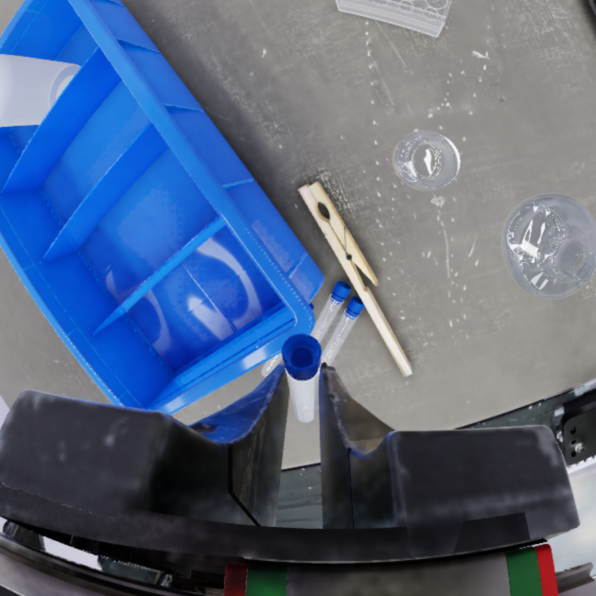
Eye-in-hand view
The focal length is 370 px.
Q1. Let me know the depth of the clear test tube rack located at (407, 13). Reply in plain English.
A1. The estimated depth of the clear test tube rack located at (407, 13) from the camera is 19.1 cm.

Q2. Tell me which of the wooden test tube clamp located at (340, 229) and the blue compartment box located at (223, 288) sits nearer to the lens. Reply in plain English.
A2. Of the two, the wooden test tube clamp located at (340, 229) and the blue compartment box located at (223, 288), the one nearest the camera is the wooden test tube clamp.

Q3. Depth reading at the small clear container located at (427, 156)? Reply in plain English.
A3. The camera is separated from the small clear container located at (427, 156) by 24.6 cm.

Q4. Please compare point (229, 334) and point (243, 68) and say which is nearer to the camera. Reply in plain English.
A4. Of point (229, 334) and point (243, 68), the camera is closer to point (243, 68).

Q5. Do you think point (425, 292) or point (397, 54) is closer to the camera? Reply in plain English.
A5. From the camera's viewpoint, the closer of point (425, 292) and point (397, 54) is point (397, 54).

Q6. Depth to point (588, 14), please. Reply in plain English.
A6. In this image, the depth of point (588, 14) is roughly 17.2 cm.

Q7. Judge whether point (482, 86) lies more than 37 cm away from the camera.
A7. No.

